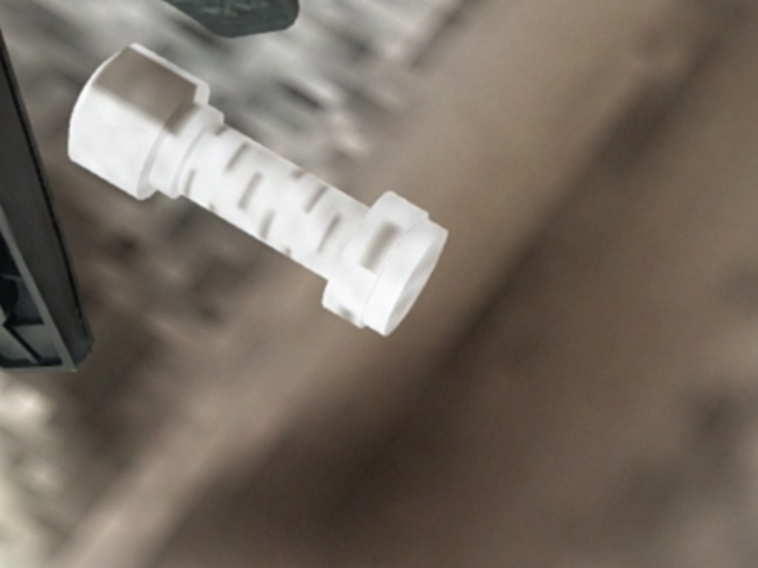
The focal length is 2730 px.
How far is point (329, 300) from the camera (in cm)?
37.5
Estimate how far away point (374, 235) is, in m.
0.371
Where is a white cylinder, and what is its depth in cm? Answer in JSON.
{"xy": [380, 245], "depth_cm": 37.0}
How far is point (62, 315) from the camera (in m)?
0.335
